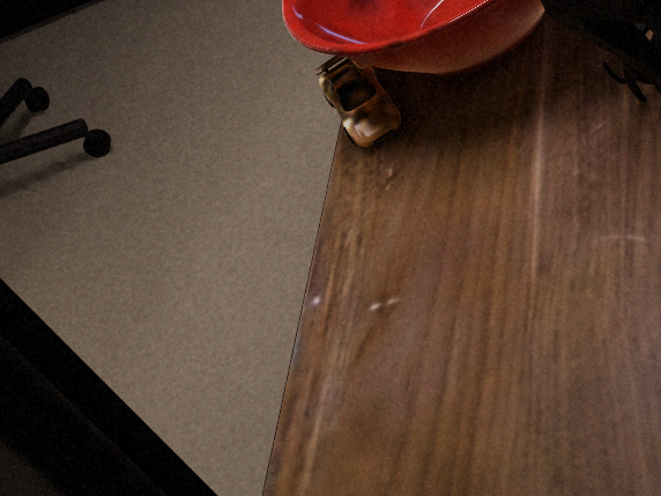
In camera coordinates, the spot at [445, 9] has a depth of 65.3 centimeters.
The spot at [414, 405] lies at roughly 48.6 centimeters from the camera.
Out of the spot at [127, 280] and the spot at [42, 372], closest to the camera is the spot at [42, 372].
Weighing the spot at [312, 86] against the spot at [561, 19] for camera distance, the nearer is the spot at [561, 19].
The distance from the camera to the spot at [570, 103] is 56.1 centimeters.
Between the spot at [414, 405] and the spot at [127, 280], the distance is 180.4 centimeters.
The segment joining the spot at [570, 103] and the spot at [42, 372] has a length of 50.8 centimeters.
